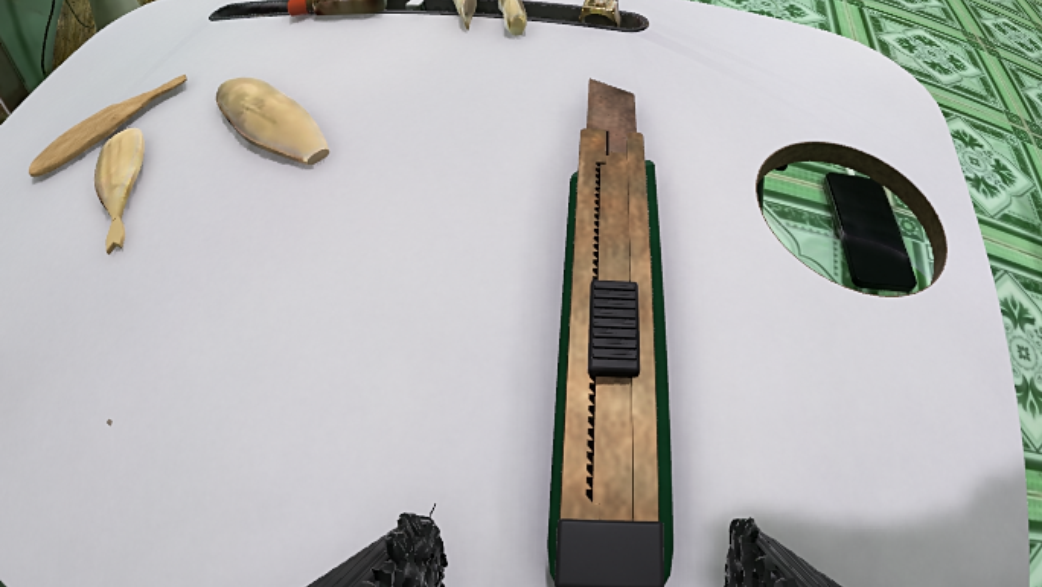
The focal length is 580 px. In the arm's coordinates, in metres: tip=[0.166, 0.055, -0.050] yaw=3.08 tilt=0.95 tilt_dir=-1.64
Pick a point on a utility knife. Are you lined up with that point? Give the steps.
Utility knife: at (604, 535)
Spot straight below the gripper: (579, 573)
Gap right in the image ≈ 0.005 m
Gap up in the image ≈ 0.008 m
Image right, in the arm's axes = (cos(yaw), sin(yaw)) = (cos(3.08), sin(3.08)) = (-0.998, 0.062)
Image up, in the arm's axes = (-sin(yaw), cos(yaw)) = (-0.062, -0.998)
Move = gap right * image right + gap up * image up = 0.005 * (-0.998, 0.062) + 0.008 * (-0.062, -0.998) = (-0.005, -0.008) m
New position = tip + move = (0.166, 0.055) + (-0.005, -0.008) = (0.161, 0.047) m
Distance to move = sqrt((-0.005)^2 + (-0.008)^2) = 0.009 m
Lined up (within 0.02 m)? 0.009 < 0.02, so yes
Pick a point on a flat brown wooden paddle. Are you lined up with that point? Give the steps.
Flat brown wooden paddle: at (89, 127)
Spot straight below the gripper: (579, 573)
Gap right in the image ≈ -0.266 m
Gap up in the image ≈ 0.182 m
Image right, in the arm's axes = (cos(yaw), sin(yaw)) = (cos(3.08), sin(3.08)) = (-0.998, 0.062)
Image up, in the arm's axes = (-sin(yaw), cos(yaw)) = (-0.062, -0.998)
Move = gap right * image right + gap up * image up = -0.266 * (-0.998, 0.062) + 0.182 * (-0.062, -0.998) = (0.254, -0.198) m
New position = tip + move = (0.166, 0.055) + (0.254, -0.198) = (0.420, -0.143) m
Distance to move = sqrt(0.254^2 + (-0.198)^2) = 0.322 m
Lined up (within 0.02 m)? 0.322 >= 0.02, so no
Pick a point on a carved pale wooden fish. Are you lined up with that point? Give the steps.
Carved pale wooden fish: at (113, 156)
Spot straight below the gripper: (579, 573)
Gap right in the image ≈ -0.221 m
Gap up in the image ≈ 0.152 m
Image right, in the arm's axes = (cos(yaw), sin(yaw)) = (cos(3.08), sin(3.08)) = (-0.998, 0.062)
Image up, in the arm's axes = (-sin(yaw), cos(yaw)) = (-0.062, -0.998)
Move = gap right * image right + gap up * image up = -0.221 * (-0.998, 0.062) + 0.152 * (-0.062, -0.998) = (0.211, -0.165) m
New position = tip + move = (0.166, 0.055) + (0.211, -0.165) = (0.377, -0.110) m
Distance to move = sqrt(0.211^2 + (-0.165)^2) = 0.268 m
Lined up (within 0.02 m)? 0.268 >= 0.02, so no
